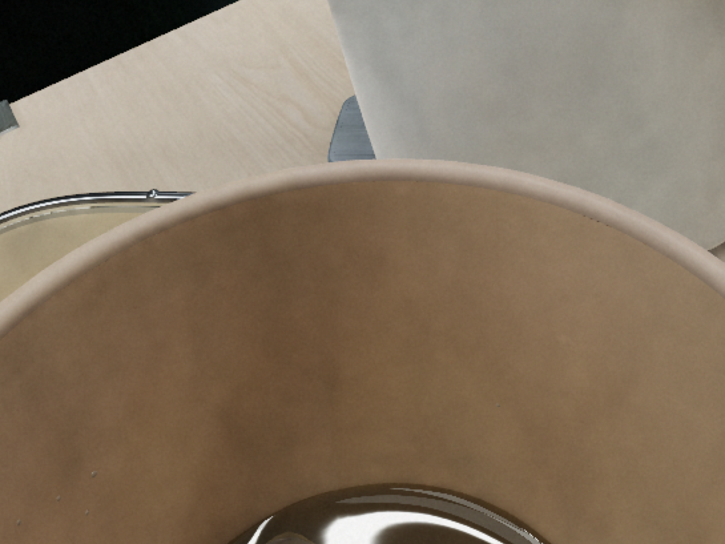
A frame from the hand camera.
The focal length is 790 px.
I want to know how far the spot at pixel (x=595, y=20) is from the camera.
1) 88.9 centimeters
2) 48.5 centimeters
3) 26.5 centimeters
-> 3
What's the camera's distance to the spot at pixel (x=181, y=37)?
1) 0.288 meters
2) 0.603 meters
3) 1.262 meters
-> 2
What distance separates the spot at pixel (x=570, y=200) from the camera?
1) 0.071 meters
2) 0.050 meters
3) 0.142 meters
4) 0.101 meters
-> 1
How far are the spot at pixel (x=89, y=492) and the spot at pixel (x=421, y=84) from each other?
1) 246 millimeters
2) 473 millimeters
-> 1
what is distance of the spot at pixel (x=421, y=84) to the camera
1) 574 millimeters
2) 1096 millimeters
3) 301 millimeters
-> 3
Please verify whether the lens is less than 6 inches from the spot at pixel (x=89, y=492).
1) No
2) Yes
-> 2
